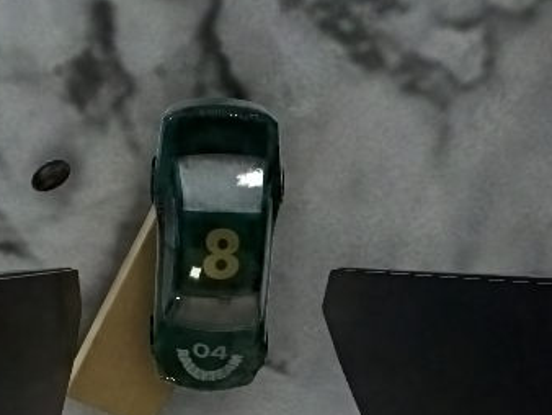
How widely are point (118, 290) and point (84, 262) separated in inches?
0.74

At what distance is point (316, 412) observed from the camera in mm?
171

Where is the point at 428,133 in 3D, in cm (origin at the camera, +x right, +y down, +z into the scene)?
(3.6, -1.9, 14.3)

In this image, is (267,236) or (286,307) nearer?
(267,236)

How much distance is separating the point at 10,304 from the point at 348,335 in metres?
0.063

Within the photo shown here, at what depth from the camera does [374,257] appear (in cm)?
15.4

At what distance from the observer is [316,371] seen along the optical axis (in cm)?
16.6

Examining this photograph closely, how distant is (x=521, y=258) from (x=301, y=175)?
2.54 inches

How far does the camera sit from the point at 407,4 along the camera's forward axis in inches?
5.10

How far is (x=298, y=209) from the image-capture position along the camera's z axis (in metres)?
0.145

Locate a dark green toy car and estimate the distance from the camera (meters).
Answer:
[219, 152], 0.105 meters

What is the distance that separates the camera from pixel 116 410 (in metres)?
0.141

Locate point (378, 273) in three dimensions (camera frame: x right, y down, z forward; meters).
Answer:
(0.015, 0.010, 0.091)

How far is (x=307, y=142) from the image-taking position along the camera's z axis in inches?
5.44

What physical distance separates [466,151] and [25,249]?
0.117m

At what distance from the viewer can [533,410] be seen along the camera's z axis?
6.0 cm
